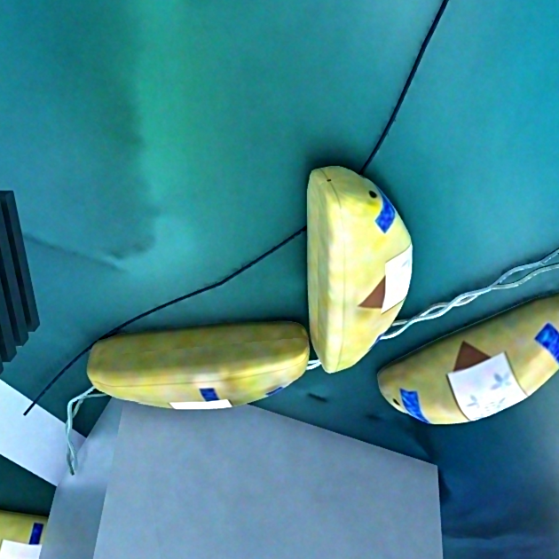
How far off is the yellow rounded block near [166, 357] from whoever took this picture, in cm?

26.9 cm.

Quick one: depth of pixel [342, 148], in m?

0.221 m.

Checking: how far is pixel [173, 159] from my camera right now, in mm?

223 mm.

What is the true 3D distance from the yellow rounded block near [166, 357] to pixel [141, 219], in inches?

2.4 in.

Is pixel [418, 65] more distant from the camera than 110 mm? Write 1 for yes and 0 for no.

1

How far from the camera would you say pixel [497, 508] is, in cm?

41.9 cm.

